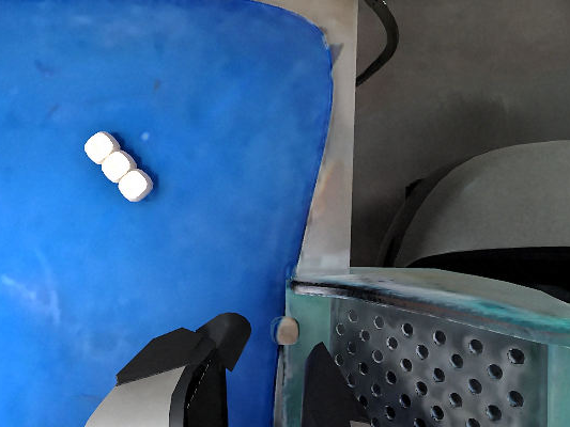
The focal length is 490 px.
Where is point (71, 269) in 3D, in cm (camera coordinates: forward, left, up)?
(16.2, 7.2, -1.9)

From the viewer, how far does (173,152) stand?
0.163m

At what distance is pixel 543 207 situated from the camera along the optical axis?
25.75 inches

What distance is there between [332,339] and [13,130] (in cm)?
12.8

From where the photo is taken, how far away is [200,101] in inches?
6.43

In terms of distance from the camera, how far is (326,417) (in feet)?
0.363

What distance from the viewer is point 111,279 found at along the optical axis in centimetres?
16.3

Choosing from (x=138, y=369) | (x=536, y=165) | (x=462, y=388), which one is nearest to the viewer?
(x=138, y=369)

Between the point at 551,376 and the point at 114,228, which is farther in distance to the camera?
the point at 114,228

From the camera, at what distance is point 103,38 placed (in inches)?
6.38

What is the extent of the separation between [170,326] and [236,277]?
2.8 cm

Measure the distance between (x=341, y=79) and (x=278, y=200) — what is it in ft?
0.154

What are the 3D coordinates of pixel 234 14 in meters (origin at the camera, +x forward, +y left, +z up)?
(0.163, 0.017, 0.067)

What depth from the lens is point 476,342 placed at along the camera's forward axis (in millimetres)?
128

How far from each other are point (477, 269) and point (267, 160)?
2.274 ft

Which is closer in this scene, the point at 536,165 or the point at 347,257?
the point at 347,257

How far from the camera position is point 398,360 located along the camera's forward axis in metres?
0.143

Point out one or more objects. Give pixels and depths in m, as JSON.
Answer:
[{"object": "dark handpiece cable", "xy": [376, 6], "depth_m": 0.164}, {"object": "dental bridge", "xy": [113, 170], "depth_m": 0.155}, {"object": "small beige crown", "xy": [280, 330], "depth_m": 0.158}]
